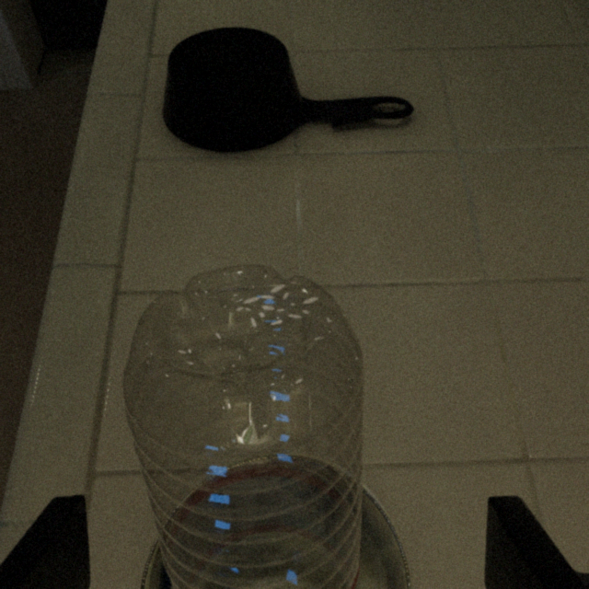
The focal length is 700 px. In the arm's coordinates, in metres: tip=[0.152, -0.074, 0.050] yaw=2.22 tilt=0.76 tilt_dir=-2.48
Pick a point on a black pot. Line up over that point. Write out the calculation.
Black pot: at (219, 93)
Spot straight below the gripper: (288, 528)
Gap right in the image: about -0.049 m
Gap up in the image: about 0.307 m
Image right, in the arm's axes = (cos(yaw), sin(yaw)) = (cos(2.22), sin(2.22)) = (-0.605, 0.797)
Image up, in the arm's axes = (-sin(yaw), cos(yaw)) = (-0.797, -0.605)
Move = gap right * image right + gap up * image up = -0.049 * (-0.605, 0.797) + 0.307 * (-0.797, -0.605) = (-0.215, -0.225) m
New position = tip + move = (0.152, -0.074) + (-0.215, -0.225) = (-0.063, -0.299) m
Length of the move = sqrt((-0.215)^2 + (-0.225)^2) = 0.311 m
Lined up already (within 0.02 m)? 0.311 >= 0.02, so no
